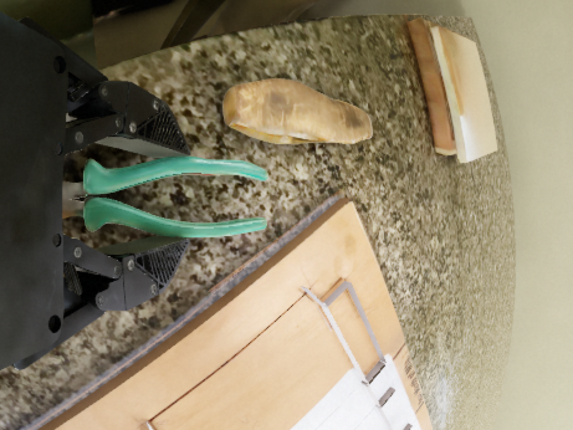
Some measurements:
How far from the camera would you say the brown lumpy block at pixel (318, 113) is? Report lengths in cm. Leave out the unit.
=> 23.4
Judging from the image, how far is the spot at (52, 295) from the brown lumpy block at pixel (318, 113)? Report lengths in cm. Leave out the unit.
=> 21.6
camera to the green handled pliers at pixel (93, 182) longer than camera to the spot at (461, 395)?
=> nope
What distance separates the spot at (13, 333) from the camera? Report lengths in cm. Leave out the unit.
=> 4.8
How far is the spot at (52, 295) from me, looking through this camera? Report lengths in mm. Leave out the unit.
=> 63
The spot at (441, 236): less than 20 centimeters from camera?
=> nope
